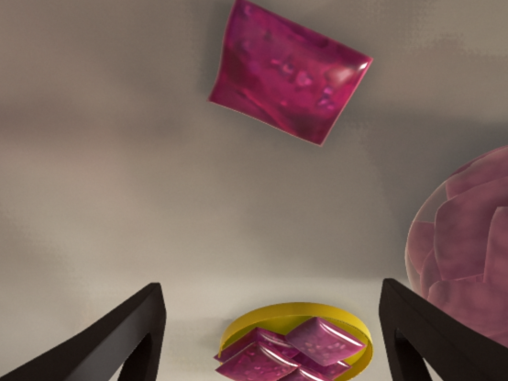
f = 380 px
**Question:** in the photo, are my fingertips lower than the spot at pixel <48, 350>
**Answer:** No.

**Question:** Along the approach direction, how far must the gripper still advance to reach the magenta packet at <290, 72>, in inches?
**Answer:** Around 2.3 inches forward.

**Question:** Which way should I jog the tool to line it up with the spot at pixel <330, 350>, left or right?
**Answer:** Right, I think.

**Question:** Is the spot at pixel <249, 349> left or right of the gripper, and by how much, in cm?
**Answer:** 1.4 centimeters to the left, more or less.

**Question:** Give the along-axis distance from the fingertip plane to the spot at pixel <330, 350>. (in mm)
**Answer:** 95 millimeters more.

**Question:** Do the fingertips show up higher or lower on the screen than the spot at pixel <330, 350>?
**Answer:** In the camera image, the fingertips appear higher than the spot at pixel <330, 350>.

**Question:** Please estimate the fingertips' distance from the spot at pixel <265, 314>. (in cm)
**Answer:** I estimate 14.1 centimeters.

